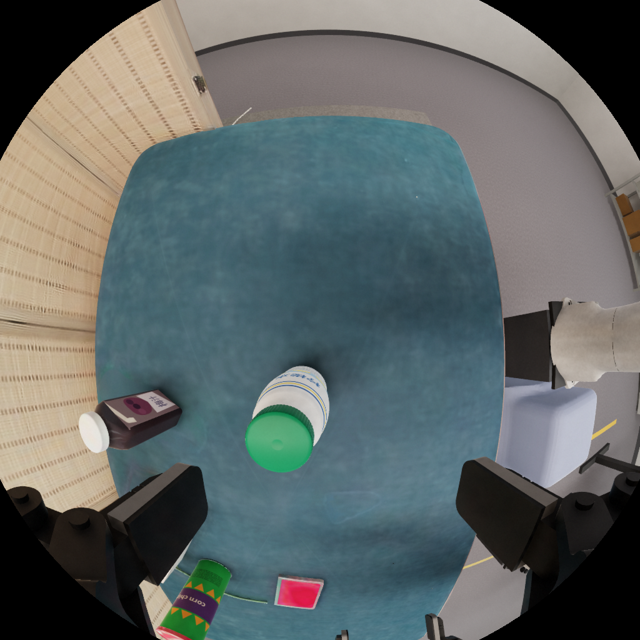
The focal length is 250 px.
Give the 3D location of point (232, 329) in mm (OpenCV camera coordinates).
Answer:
(-122, 14, 330)

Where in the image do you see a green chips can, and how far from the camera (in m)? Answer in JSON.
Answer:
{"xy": [214, 578], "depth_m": 0.236}

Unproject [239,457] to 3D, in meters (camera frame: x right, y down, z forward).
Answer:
(-0.118, 0.201, 0.309)

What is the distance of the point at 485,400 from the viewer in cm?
31.5

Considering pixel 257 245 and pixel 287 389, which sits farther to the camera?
pixel 257 245

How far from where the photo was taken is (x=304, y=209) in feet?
1.143

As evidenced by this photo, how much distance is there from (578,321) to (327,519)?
0.546m

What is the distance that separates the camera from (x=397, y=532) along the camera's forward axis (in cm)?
29.1

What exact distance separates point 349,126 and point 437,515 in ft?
2.375

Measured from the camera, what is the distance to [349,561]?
284 millimetres

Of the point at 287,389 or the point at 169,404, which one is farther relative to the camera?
the point at 169,404

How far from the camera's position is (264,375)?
0.323 m

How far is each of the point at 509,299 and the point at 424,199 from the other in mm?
1153

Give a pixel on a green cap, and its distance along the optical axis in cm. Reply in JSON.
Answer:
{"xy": [272, 449], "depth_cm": 12.9}

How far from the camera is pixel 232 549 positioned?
11.29 inches

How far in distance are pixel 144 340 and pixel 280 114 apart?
5.491 feet

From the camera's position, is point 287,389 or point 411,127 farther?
point 411,127

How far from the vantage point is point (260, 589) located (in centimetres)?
27.2

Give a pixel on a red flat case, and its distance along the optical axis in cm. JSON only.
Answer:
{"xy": [309, 591], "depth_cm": 26.5}

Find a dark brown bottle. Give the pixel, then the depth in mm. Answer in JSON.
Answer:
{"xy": [159, 411], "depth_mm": 267}

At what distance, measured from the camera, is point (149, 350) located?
1.072 ft
